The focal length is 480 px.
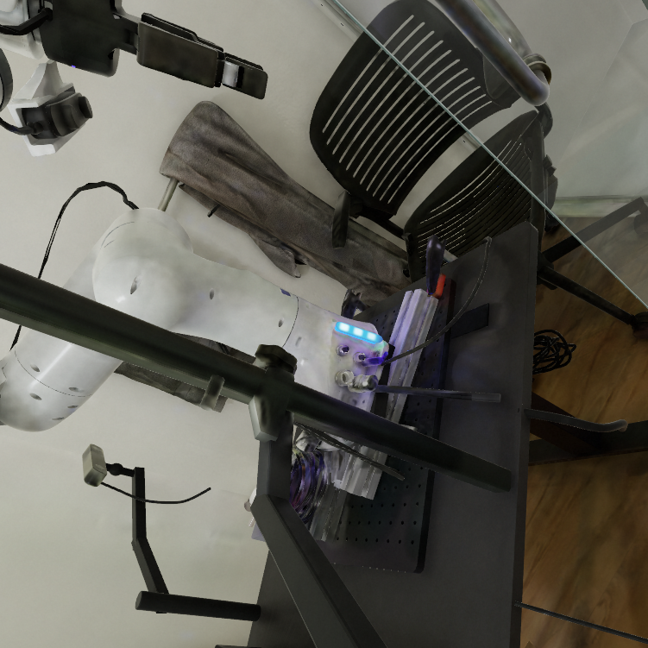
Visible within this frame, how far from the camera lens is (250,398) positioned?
1.240 feet

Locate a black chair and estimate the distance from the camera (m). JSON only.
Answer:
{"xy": [361, 200], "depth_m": 1.437}

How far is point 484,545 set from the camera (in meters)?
0.50

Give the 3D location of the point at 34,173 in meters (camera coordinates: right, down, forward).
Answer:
(-0.657, -0.321, 1.270)

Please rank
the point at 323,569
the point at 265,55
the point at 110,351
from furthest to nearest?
the point at 265,55
the point at 110,351
the point at 323,569

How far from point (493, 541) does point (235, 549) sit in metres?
1.35

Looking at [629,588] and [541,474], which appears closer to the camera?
[629,588]

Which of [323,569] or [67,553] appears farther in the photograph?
[67,553]

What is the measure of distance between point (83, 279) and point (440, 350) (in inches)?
19.46

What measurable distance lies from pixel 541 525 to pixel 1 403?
124.0 cm

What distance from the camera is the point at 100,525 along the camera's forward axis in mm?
1444

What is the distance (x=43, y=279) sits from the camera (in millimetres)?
1305

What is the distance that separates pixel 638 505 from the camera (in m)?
1.02

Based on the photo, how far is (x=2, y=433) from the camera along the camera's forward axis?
4.335ft

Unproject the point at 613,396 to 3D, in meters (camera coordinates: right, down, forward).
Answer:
(0.791, 0.204, 1.206)

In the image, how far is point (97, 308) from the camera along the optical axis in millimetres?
338

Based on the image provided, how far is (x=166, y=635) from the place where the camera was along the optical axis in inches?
62.19

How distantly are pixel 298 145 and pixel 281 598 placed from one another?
1.18 meters
